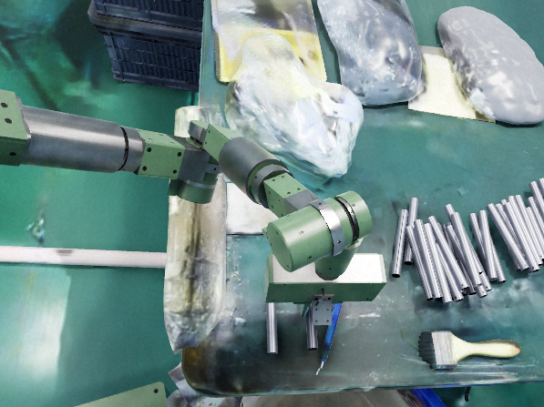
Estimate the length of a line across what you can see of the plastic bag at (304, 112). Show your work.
Physical size ≈ 25.7 cm
Opposite edges: (237, 71), (355, 143)
Size in the image = √((355 − 237)² + (143 − 71)²) = 138 px
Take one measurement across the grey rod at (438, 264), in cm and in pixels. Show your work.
Physical size ≈ 14.2 cm
Opposite edges: (428, 223), (448, 303)
Size in the image = √((448 − 428)² + (303 − 223)²) = 82 px
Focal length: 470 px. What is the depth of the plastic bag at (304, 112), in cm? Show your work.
Depth = focal length × physical size ÷ size in the image = 470 × 25.7 ÷ 138 = 87.5 cm
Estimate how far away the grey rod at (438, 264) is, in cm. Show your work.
Depth = focal length × physical size ÷ size in the image = 470 × 14.2 ÷ 82 = 81.4 cm
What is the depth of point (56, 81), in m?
1.855
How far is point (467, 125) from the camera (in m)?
1.026
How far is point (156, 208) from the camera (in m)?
1.691
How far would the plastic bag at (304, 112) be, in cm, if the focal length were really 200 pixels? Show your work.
Depth = focal length × physical size ÷ size in the image = 200 × 25.7 ÷ 138 = 37.2 cm
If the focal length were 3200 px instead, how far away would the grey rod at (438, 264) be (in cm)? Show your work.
Depth = focal length × physical size ÷ size in the image = 3200 × 14.2 ÷ 82 = 554.1 cm
